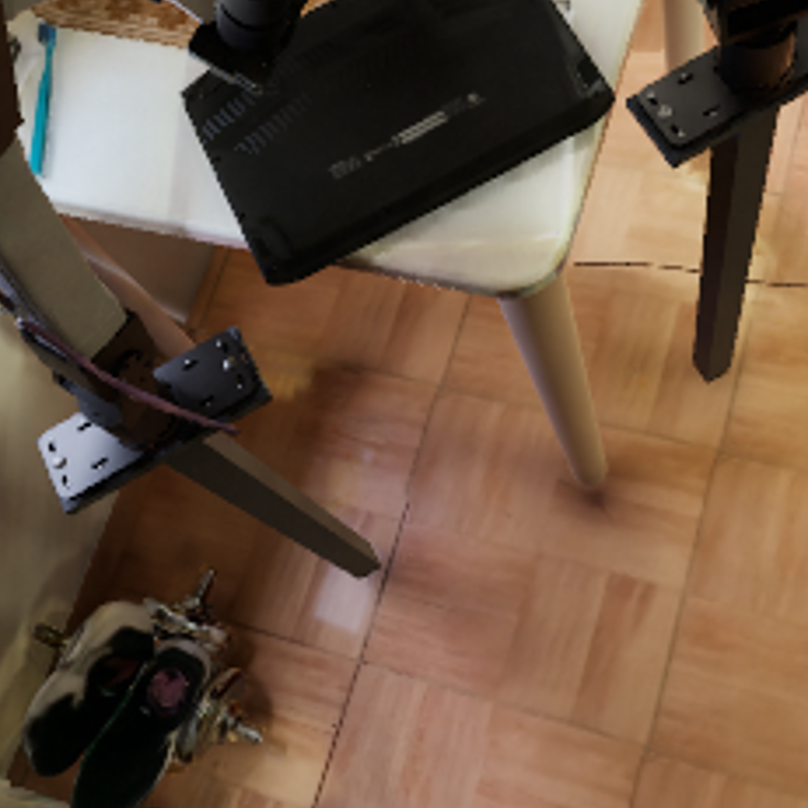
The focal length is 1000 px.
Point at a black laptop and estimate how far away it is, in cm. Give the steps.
Location: (456, 110)
Opposite edges: (224, 189), (559, 8)
Size in the image = sqrt((559 - 224)^2 + (189 - 8)^2) = 381 px
Physical size ≈ 35.8 cm
Distance from the camera = focal length * physical size / size in the image = 1000 * 35.8 / 381 = 94.0 cm
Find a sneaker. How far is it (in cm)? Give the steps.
Location: (124, 785)
Opposite edges: (108, 719), (172, 751)
Size in the image = sqrt((172 - 108)^2 + (751 - 719)^2) = 72 px
Physical size ≈ 9.7 cm
Distance from the camera = focal length * physical size / size in the image = 1000 * 9.7 / 72 = 134.7 cm
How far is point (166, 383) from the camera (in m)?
0.883
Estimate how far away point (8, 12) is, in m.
0.552
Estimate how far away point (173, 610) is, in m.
1.449
